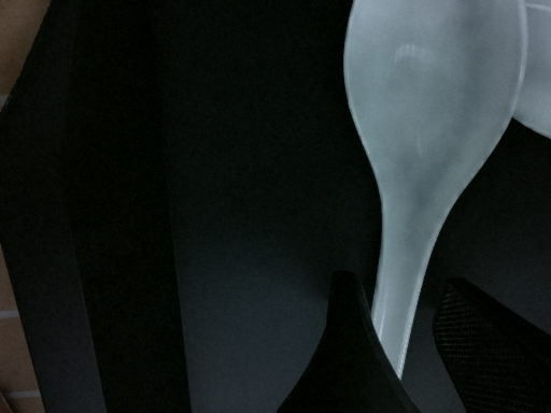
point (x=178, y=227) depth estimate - 122 mm
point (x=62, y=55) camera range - 88 mm
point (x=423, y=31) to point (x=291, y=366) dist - 118 mm
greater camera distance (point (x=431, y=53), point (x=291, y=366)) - Point (x=291, y=366)
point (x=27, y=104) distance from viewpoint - 89 mm
